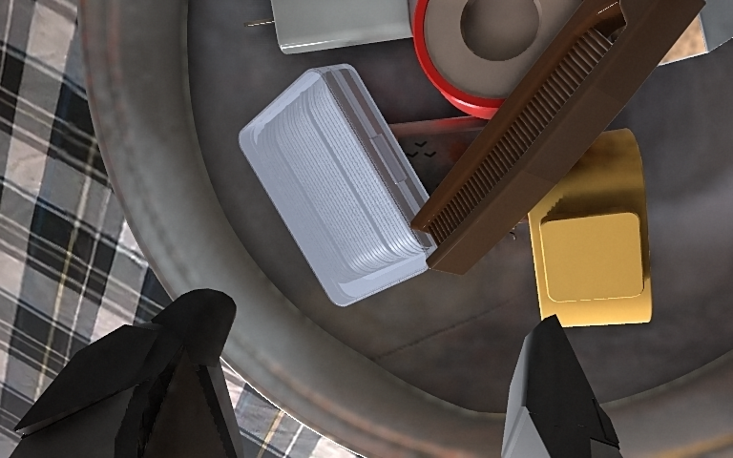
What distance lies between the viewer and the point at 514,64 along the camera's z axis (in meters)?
0.16

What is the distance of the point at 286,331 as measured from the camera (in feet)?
0.73

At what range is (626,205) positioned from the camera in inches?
5.86

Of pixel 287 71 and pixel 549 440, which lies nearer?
pixel 549 440

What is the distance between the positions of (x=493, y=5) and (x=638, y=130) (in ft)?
0.23

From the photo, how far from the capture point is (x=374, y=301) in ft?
0.77

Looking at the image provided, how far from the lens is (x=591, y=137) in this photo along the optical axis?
0.450 feet

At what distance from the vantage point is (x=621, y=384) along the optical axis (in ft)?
0.68

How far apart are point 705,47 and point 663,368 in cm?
12.4

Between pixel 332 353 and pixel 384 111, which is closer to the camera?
pixel 384 111

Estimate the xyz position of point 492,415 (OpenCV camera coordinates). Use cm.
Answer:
(5.1, 7.5, 21.6)

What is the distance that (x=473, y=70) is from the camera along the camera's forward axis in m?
0.16

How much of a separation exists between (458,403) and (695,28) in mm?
156

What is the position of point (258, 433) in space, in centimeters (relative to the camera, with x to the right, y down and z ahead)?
(-5.9, 11.1, 28.9)

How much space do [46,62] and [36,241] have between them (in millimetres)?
96

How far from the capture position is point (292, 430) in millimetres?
282

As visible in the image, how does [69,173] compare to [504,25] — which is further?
[69,173]
